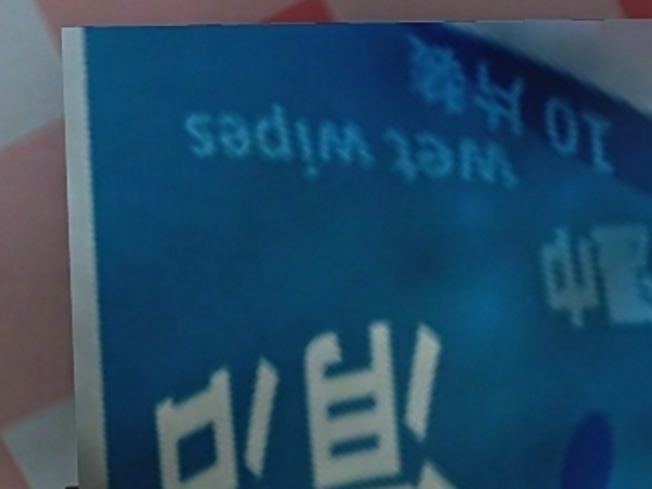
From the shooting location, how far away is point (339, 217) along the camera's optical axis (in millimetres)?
134

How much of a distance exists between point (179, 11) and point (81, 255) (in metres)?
0.052

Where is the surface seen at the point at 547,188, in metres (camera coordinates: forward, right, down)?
(0.133, 0.019, -0.005)

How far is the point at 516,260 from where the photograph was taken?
0.435 ft

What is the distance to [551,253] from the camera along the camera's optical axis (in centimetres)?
13.3

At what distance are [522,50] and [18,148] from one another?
0.254 feet

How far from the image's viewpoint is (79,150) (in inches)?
5.43

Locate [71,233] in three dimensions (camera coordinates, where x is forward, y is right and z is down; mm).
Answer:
(140, -22, -1)

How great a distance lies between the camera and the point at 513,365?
13.3 centimetres

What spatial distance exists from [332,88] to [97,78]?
0.067ft

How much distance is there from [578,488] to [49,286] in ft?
0.268

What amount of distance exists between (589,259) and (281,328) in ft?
0.087

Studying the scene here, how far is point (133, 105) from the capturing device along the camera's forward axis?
13.6 cm

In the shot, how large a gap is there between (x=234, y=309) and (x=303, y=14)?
0.057 metres

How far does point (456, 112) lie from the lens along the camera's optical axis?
13.3cm

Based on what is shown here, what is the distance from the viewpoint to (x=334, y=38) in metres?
0.134

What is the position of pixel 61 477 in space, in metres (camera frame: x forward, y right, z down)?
(0.198, -0.033, 0.029)

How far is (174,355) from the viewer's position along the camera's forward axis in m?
0.138
